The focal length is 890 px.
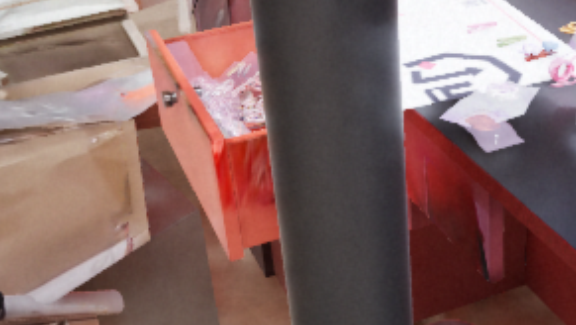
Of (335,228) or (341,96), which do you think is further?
(335,228)

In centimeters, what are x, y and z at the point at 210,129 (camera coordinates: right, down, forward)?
(-8.8, -3.8, 102.3)

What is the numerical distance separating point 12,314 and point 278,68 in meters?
0.809

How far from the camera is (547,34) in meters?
1.063

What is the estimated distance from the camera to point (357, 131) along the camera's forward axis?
2.537 ft

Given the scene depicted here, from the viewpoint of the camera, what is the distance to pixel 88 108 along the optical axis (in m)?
1.513

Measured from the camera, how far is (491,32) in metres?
1.085

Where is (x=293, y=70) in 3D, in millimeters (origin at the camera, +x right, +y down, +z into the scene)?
(5, -78, 750)

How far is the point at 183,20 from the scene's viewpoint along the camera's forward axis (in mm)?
1525

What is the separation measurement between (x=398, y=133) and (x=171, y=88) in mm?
465

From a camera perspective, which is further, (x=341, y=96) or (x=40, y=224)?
(x=40, y=224)

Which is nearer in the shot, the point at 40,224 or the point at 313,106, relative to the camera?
the point at 313,106

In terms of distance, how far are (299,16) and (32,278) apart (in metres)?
0.870

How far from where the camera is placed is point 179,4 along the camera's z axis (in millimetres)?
1506

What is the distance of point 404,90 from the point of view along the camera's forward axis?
0.970m

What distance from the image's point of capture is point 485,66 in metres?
1.002

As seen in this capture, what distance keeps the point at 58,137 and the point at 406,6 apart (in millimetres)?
634
